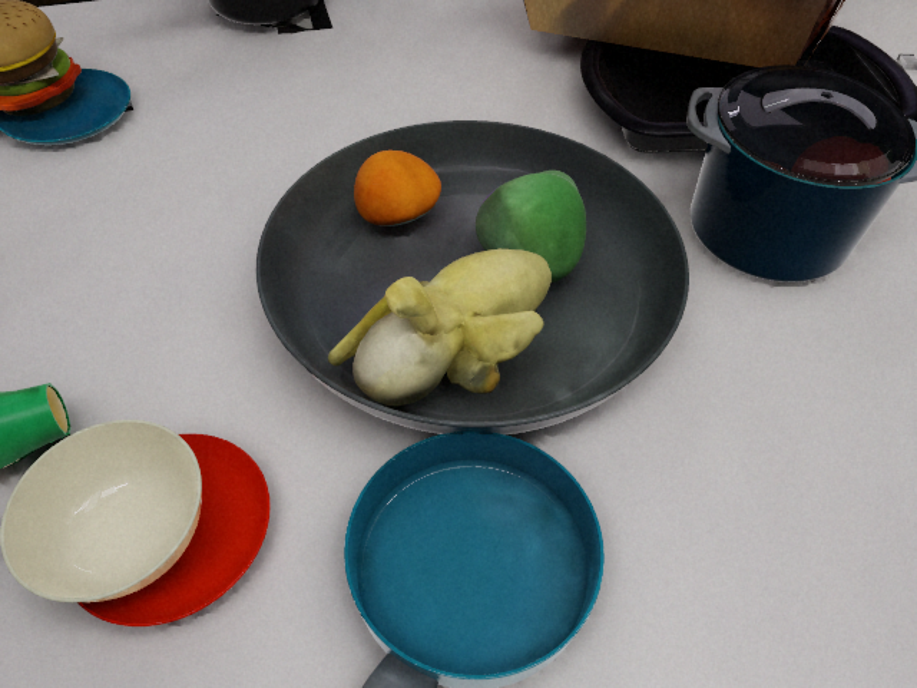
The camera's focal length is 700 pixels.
> What depth would a depth sensor at the camera report for the pale yellow toy food at <472, 297> in centimeters? Round it.
35 cm
> How far does the pale yellow toy food at <472, 297> extend at its longest in centimeters? Round it.
11 cm
